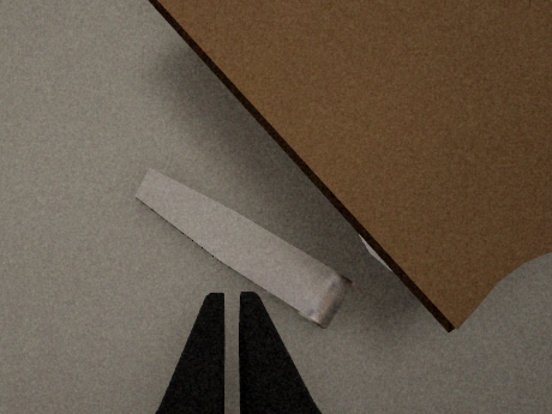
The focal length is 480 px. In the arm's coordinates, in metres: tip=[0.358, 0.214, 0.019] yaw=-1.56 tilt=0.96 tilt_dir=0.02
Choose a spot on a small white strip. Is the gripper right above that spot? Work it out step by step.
Small white strip: at (227, 243)
Going straight down, the gripper lands at: (229, 323)
Offset right in the image ~ -0.001 m
Offset up in the image ~ 0.023 m
Image right, in the arm's axes = (cos(yaw), sin(yaw)) = (cos(-1.56), sin(-1.56)) = (0.011, -1.000)
Image up, in the arm's axes = (-sin(yaw), cos(yaw)) = (1.000, 0.011)
Move = offset right * image right + offset up * image up = -0.001 * (0.011, -1.000) + 0.023 * (1.000, 0.011) = (0.023, 0.001) m
Goal = tip + move = (0.358, 0.214) + (0.023, 0.001) = (0.381, 0.215) m
Distance to move = sqrt(0.023**2 + 0.001**2) = 0.023 m
Lined up (within 0.02 m)? 0.023 >= 0.02, so no
